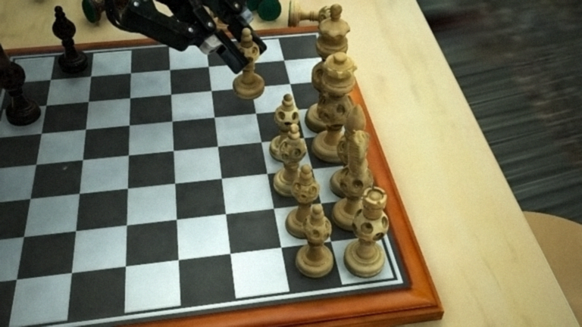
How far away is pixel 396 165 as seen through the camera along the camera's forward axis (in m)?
0.576

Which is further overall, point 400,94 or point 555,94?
point 555,94

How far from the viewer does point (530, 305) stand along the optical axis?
0.474 metres

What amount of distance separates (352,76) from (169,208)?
18.4cm

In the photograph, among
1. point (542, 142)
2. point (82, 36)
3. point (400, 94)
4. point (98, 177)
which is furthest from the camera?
point (542, 142)

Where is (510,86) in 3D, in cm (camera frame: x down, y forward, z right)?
(-27.3, 220.3, 77.8)

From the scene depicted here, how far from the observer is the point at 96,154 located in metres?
0.551

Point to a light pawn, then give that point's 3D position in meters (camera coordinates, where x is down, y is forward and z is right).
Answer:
(254, 85), at (-0.070, 0.559, -0.033)

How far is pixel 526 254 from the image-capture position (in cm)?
50.8

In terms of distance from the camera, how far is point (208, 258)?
0.475 m

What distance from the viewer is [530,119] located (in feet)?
6.822

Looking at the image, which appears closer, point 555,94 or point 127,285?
point 127,285

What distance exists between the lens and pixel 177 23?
0.504m

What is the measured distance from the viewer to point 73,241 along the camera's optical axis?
484 millimetres

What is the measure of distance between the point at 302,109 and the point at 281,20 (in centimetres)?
18.7

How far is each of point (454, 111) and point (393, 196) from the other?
0.153 m

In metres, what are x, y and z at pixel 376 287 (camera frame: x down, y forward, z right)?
(0.092, 0.460, 0.063)

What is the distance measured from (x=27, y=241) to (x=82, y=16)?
0.353m
